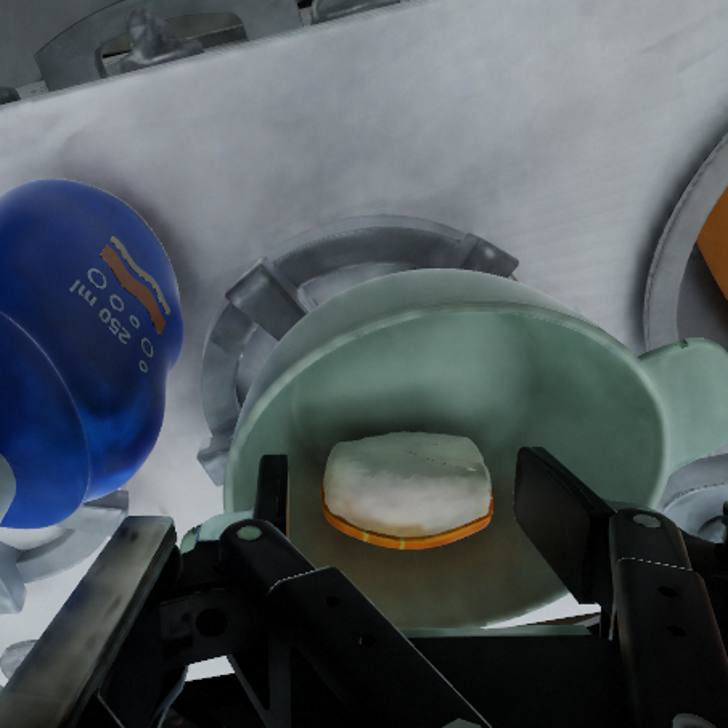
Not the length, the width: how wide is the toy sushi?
about 3.7 centimetres
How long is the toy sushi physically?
about 5.3 centimetres
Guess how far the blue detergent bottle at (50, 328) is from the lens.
about 13.4 centimetres
